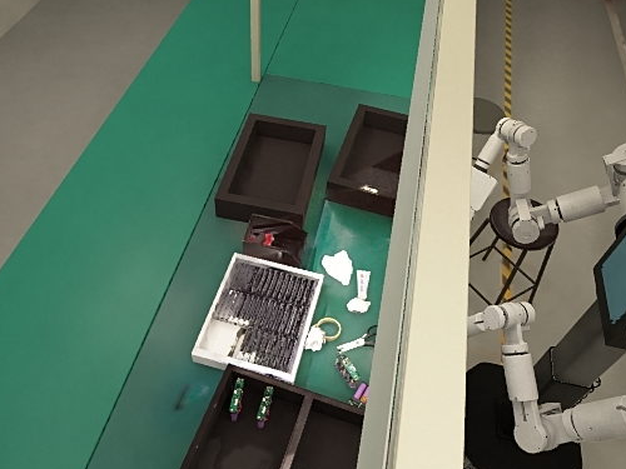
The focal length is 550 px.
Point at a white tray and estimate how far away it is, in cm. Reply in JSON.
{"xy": [214, 337], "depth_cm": 193.9}
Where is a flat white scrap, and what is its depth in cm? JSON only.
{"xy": [337, 270], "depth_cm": 216.3}
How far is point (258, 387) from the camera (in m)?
1.79
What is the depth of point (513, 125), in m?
1.79
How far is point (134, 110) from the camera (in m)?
2.74
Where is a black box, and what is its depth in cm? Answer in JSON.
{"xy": [279, 158], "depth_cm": 253.8}
